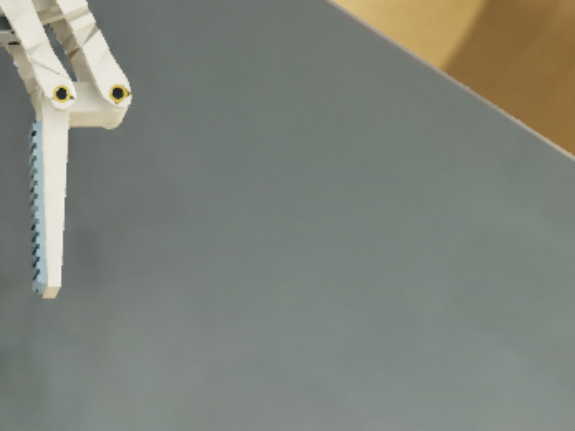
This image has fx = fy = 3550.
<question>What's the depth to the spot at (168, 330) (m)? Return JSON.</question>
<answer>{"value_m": 1.2}</answer>
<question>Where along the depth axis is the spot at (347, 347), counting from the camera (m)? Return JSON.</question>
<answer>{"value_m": 1.2}</answer>
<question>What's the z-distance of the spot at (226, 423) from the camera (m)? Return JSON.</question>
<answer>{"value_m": 1.2}</answer>
